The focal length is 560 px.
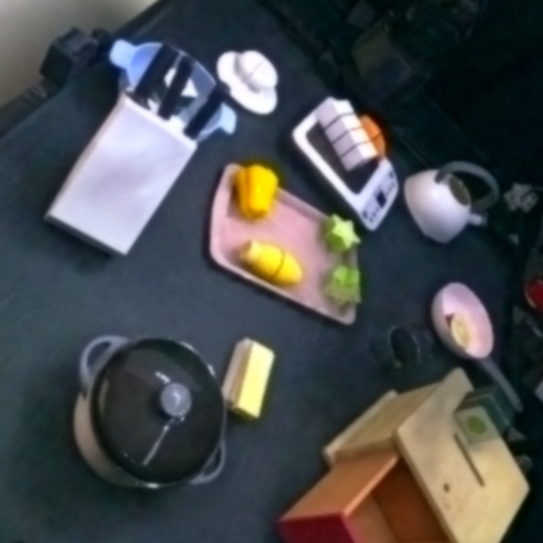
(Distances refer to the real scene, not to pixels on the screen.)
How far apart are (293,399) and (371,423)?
0.095 metres

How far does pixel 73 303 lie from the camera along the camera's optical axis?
499 millimetres

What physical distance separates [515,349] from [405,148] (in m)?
0.385

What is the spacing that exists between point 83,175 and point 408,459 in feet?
1.279

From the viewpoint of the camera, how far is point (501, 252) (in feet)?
3.487

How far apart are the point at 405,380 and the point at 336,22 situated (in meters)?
0.671

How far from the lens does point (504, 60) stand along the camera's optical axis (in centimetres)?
101.6

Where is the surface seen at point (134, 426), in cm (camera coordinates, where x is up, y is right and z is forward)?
(-11.5, -10.2, 41.7)

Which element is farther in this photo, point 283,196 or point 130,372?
point 283,196

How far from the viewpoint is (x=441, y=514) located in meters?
0.523

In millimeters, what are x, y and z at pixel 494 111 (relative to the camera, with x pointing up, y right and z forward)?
(309, 428, 1079)

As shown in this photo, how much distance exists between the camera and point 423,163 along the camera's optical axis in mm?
1000

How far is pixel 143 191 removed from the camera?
0.484 meters

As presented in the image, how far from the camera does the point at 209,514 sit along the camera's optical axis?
0.501 meters

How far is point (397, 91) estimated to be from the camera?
0.907 m

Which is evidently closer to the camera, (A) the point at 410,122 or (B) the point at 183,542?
(B) the point at 183,542
